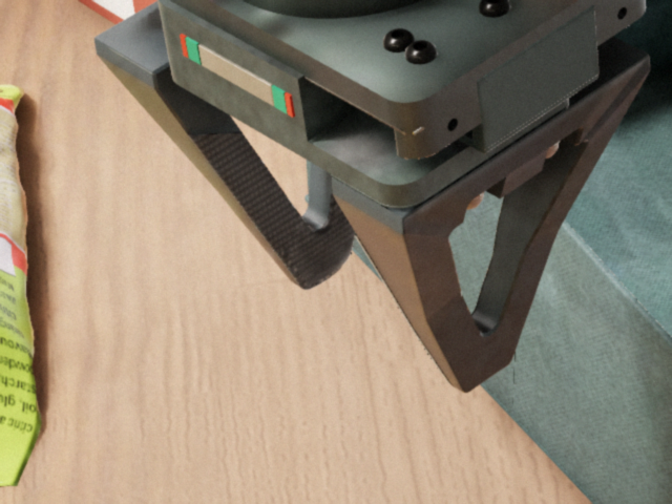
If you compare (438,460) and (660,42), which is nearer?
(438,460)

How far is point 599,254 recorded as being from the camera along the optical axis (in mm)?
779

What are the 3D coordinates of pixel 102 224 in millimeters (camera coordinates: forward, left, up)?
(804, 70, 8)

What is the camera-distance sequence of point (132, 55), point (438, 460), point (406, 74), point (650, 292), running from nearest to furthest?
1. point (406, 74)
2. point (132, 55)
3. point (438, 460)
4. point (650, 292)

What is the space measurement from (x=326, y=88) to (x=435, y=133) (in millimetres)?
24

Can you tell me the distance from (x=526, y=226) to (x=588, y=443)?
0.15m

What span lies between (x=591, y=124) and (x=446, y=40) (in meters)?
0.05

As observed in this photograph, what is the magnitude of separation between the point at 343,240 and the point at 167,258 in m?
0.20

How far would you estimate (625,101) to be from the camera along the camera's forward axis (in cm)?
53.4

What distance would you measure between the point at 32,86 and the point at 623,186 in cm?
19.6

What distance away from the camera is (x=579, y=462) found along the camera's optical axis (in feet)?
2.30

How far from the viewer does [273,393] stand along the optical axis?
742 mm

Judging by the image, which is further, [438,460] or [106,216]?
[106,216]

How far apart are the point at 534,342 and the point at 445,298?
16.7cm

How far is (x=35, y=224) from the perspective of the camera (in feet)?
2.64

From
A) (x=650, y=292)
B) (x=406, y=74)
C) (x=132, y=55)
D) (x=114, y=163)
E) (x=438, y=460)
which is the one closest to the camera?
(x=406, y=74)

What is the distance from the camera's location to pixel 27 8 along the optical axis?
0.90 metres

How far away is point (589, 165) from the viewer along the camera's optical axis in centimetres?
54.4

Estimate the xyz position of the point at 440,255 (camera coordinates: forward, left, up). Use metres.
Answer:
(0.520, -0.020, -0.001)

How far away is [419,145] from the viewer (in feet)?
1.60

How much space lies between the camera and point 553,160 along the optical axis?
0.54 meters

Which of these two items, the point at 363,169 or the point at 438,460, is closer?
the point at 363,169

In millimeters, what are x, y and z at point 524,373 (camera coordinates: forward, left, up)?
(713, -50, -32)
